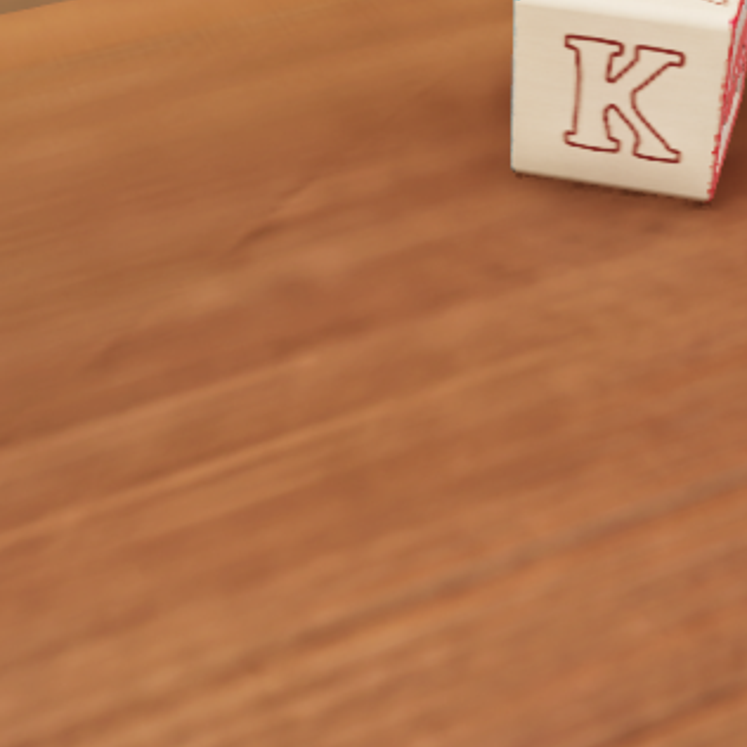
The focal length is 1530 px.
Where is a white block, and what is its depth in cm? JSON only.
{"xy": [606, 53], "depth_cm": 20.9}
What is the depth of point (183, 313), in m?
0.207
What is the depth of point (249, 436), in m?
0.191
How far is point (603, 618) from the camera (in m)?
0.170
